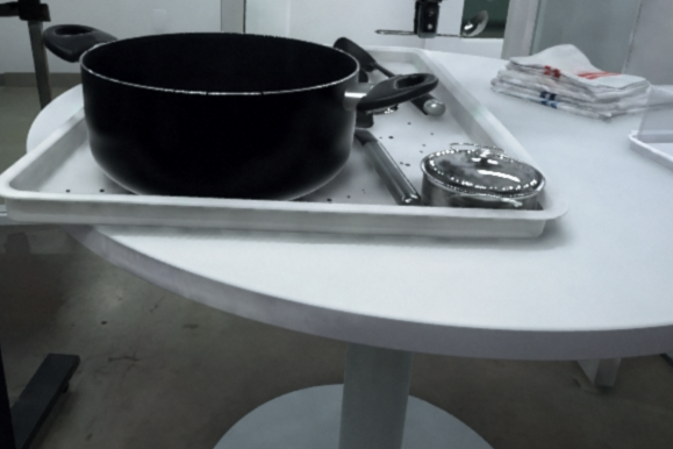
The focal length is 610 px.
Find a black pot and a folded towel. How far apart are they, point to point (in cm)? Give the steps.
Black pot: pixel (201, 115), depth ≈ 44.3 cm
Folded towel: pixel (532, 70), depth ≈ 87.4 cm
Gap across the image ≈ 40.8 cm
Depth gap = 87.4 − 44.3 = 43.1 cm
Straight-line distance = √(gap across the image² + depth gap²) = √(40.8² + 43.1²) = 59.3 cm
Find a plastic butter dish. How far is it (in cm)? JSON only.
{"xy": [649, 154], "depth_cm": 67.4}
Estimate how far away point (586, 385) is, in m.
1.369
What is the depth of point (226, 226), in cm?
47.0
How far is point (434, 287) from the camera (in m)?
0.414
